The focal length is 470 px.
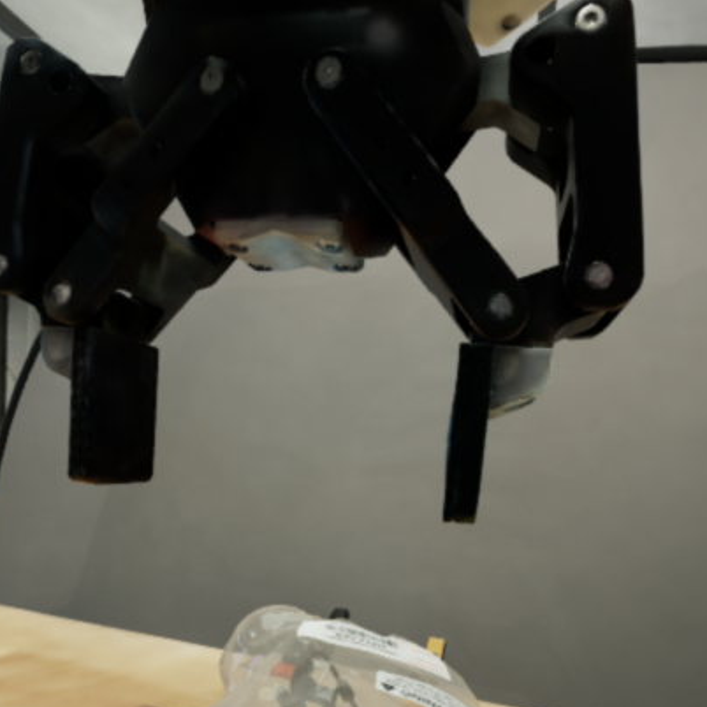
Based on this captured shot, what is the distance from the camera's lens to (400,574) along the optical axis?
2.185ft

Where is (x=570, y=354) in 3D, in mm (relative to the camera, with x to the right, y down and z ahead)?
(314, 14, 657)

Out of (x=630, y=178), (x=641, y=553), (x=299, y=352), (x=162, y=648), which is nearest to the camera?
(x=630, y=178)

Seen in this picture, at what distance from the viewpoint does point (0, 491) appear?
1.010 m

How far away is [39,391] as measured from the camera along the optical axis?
102.1 centimetres

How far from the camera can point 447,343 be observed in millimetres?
729

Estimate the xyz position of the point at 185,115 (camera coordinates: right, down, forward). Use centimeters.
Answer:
(-3.3, -4.5, 12.0)

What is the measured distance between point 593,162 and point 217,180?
0.260ft

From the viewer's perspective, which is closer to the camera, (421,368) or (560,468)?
(560,468)

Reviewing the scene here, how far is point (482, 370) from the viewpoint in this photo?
96mm

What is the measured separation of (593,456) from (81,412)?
0.647 meters

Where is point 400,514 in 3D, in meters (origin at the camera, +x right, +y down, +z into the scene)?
(0.077, 0.262, 0.690)

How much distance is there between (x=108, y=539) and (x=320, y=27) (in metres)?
0.989

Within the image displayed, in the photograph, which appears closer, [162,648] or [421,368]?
[162,648]

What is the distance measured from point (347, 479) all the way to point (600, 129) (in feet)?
2.264

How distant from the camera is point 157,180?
0.119 metres

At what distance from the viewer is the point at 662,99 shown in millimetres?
701

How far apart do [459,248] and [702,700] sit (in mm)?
749

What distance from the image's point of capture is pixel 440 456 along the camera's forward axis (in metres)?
0.690

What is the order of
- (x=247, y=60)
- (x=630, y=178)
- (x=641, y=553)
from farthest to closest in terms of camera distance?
(x=641, y=553)
(x=247, y=60)
(x=630, y=178)

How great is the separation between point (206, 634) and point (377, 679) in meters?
0.663

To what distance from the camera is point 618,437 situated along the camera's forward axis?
604 mm

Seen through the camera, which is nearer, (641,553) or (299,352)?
(641,553)
